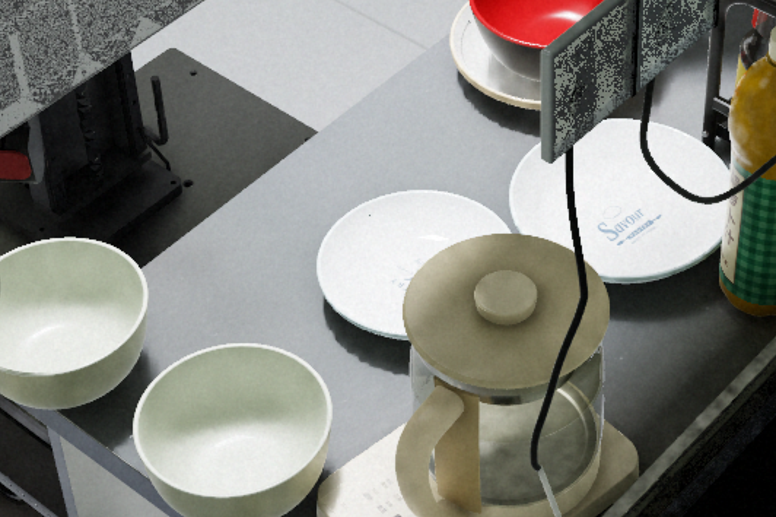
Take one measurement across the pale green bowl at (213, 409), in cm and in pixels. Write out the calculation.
Physical span ≈ 14.8 cm
Edges: (132, 435), (329, 435)
Apparent span = 329 - 132 = 197 px
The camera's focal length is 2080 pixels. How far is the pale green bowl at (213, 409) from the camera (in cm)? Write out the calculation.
Depth = focal length * physical span / apparent span = 2080 * 14.8 / 197 = 156.3 cm
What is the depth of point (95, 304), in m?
1.736
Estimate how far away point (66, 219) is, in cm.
238.3
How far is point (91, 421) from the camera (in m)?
1.667
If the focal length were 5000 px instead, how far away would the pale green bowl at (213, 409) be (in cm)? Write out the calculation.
Depth = focal length * physical span / apparent span = 5000 * 14.8 / 197 = 375.6 cm
